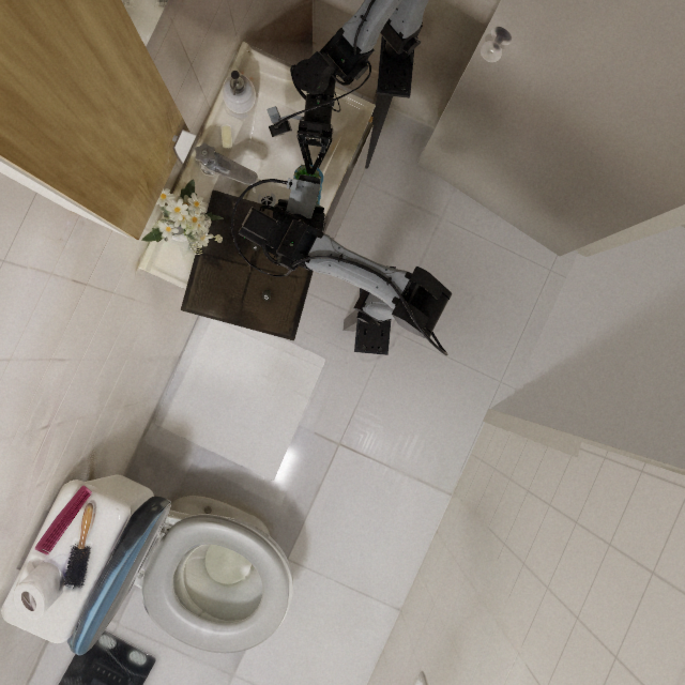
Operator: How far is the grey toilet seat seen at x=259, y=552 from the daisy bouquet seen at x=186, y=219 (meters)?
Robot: 1.07 metres
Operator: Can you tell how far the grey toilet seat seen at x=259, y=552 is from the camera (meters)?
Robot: 1.90 metres
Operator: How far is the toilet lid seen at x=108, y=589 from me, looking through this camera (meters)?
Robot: 1.46 metres
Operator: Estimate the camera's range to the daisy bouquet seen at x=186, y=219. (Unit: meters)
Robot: 1.32 metres
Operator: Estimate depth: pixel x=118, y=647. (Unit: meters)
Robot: 2.30 metres
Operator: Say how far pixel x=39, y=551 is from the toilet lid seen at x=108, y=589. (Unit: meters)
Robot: 0.24 metres
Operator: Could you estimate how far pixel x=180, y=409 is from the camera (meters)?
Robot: 2.33 metres
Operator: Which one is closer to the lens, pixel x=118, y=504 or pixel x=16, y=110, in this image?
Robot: pixel x=16, y=110
